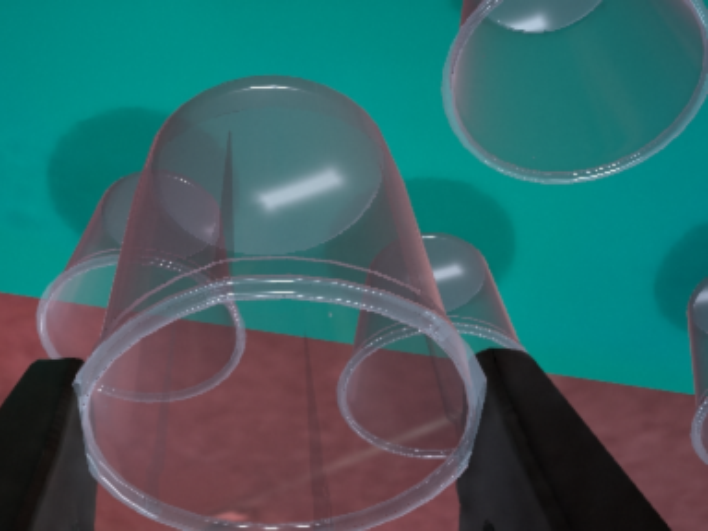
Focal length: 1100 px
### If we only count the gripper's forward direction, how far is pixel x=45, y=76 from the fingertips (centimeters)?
About 11.7 cm.

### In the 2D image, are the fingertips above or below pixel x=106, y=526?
In the 2D image, the fingertips are above pixel x=106, y=526.

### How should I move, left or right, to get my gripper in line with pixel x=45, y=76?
It's left for pixel x=45, y=76.

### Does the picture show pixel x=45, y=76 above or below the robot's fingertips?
In the picture, pixel x=45, y=76 is above the robot's fingertips.

